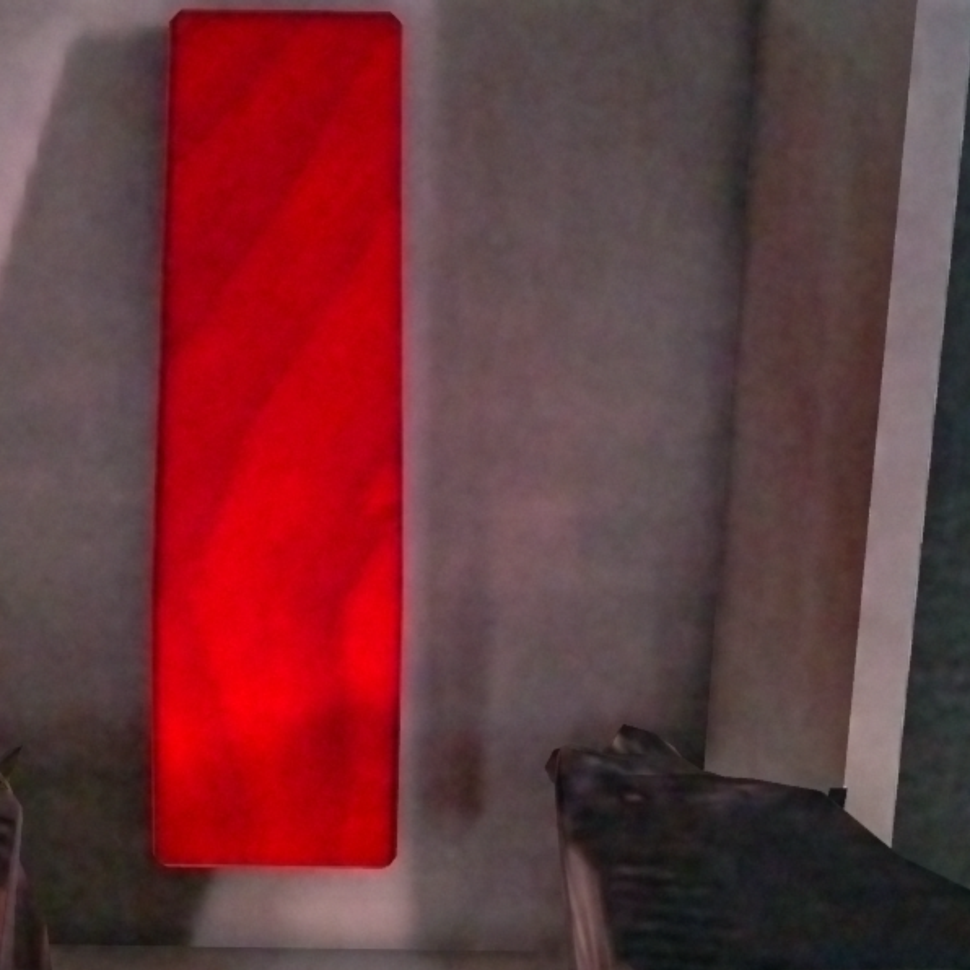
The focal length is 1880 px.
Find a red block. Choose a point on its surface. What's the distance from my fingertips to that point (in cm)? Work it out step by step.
Where the fingertips would meet: pixel (294, 783), depth ≈ 10.0 cm
Red block: pixel (249, 523), depth ≈ 10.4 cm
Ahead = object depth - fingertip depth = 10.4 - 10.0 = 0.4 cm
Right of the fingertips ≈ -0.3 cm
Down from the fingertips ≈ -1.4 cm
Straight-line distance = √(ahead² + right² + down²) = √(0.4² + (-0.3)² + (-1.4)²) = 1.5 cm
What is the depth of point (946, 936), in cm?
7.1
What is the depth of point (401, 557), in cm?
10.4
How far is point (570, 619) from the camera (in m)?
0.13
